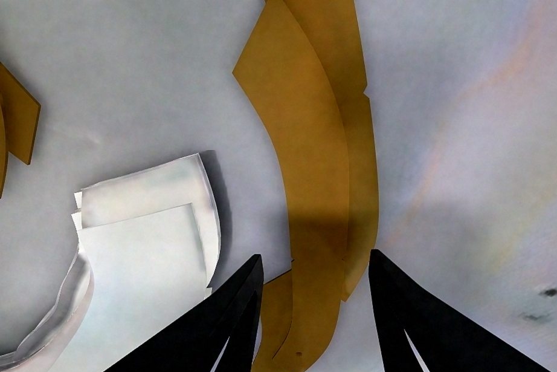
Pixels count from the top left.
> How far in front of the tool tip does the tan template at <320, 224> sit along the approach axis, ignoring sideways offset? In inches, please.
About 0.7 inches.
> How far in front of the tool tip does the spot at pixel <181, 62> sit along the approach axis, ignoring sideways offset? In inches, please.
About 0.9 inches.
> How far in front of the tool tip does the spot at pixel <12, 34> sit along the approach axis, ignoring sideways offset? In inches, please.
About 0.8 inches.
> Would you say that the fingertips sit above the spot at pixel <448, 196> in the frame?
No.
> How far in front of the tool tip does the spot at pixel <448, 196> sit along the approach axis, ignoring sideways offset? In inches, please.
About 0.9 inches.
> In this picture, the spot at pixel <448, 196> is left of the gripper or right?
Right.
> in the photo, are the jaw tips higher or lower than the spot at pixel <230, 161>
Lower.
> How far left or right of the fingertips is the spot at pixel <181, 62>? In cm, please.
4.9 centimeters to the left.
